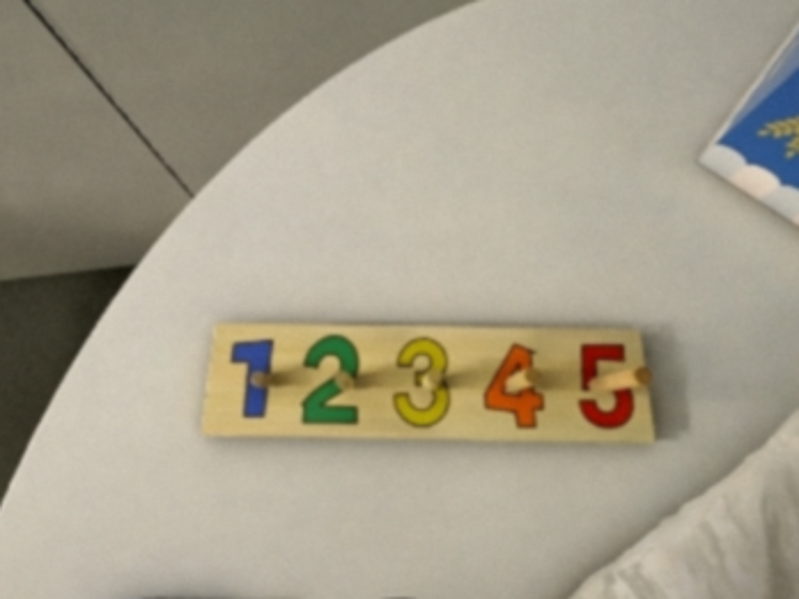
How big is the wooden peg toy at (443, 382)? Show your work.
Physical size ≈ 20.1 cm
Endpoints: (209, 379), (646, 386)
Apparent size = √((646 − 209)² + (386 − 379)²) = 437 px
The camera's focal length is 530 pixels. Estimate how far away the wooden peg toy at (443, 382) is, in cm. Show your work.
Distance from the camera = focal length × physical size / apparent size = 530 × 20.1 / 437 = 24.4 cm
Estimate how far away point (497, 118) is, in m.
0.33
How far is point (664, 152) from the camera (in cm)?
31.8
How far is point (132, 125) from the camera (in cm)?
83.7
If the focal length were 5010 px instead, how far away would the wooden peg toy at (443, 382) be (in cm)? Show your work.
Distance from the camera = focal length × physical size / apparent size = 5010 × 20.1 / 437 = 230.4 cm
